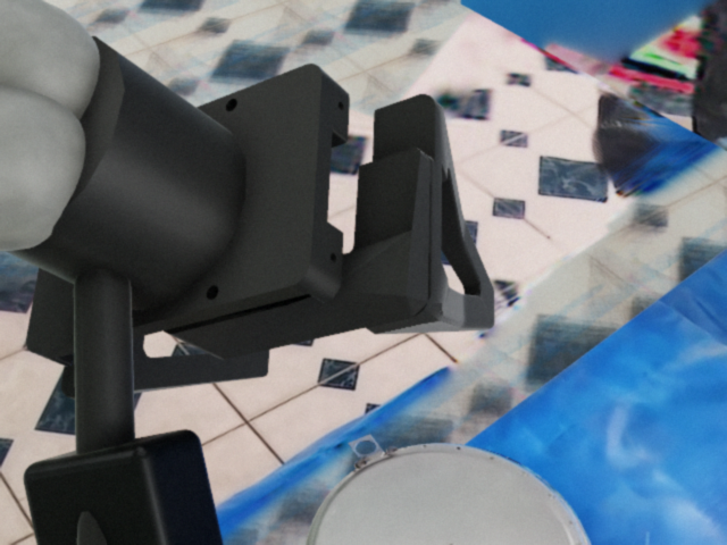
Of the spot at (311,335) and the spot at (39,191), the one with the larger depth is the spot at (311,335).
The spot at (223,353) sits 30.1 centimeters from the camera.
The spot at (42,477) sits 25.9 centimeters from the camera.
As the crow flies, the spot at (156,227) to the spot at (245,162) is 3.6 centimeters.
Judging by eye, the spot at (245,162) is 28.8 centimeters from the camera.
As the crow flies, the spot at (42,477) to the spot at (311,335) is 7.6 centimeters.
Going straight from the spot at (223,353) to the spot at (449,291) covers 6.5 centimeters.
